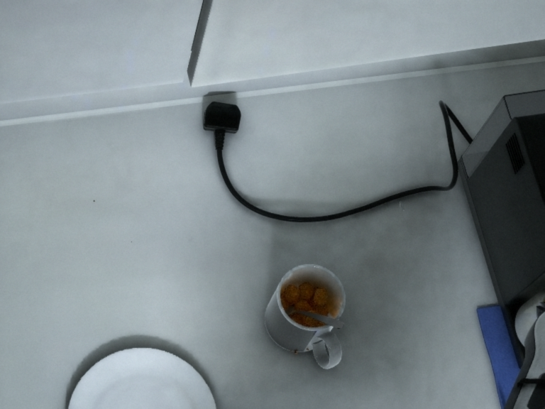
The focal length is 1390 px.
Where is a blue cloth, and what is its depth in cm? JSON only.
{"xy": [499, 346], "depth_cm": 187.9}
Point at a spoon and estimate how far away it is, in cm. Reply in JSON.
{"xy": [328, 320], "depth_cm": 174.9}
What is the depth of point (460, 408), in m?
1.842
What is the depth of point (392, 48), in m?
1.257
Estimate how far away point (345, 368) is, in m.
1.836
